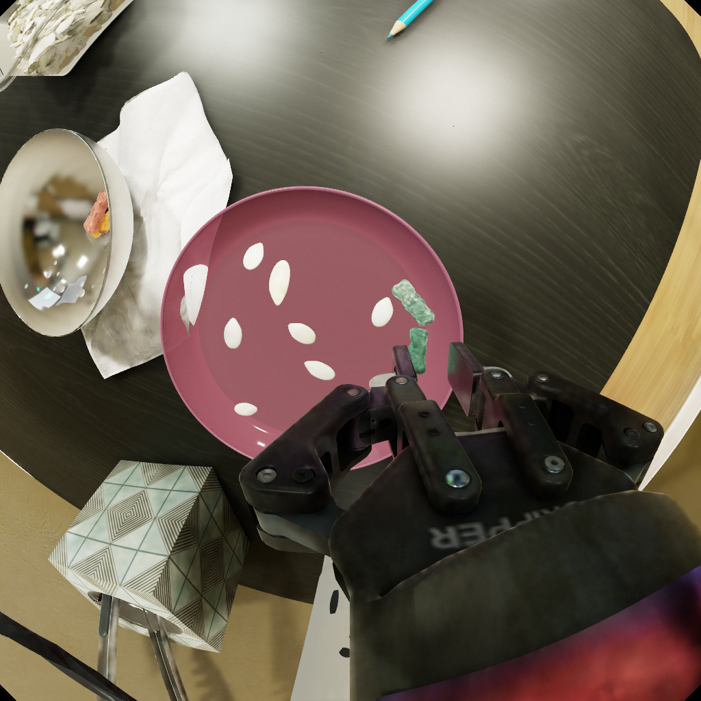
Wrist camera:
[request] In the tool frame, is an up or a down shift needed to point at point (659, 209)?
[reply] Up
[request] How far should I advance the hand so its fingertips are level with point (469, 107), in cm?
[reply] 4.3 centimetres
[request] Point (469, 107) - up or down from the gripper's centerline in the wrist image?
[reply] Up
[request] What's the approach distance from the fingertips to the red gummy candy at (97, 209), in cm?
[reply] 2.4 centimetres
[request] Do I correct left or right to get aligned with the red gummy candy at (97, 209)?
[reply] Left
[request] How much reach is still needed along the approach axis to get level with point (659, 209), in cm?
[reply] 4.3 centimetres
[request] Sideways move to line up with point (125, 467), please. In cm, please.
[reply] Left: 24.9 centimetres
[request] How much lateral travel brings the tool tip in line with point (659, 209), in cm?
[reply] Right: 20.3 centimetres
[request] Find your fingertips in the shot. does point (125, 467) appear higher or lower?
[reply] Lower
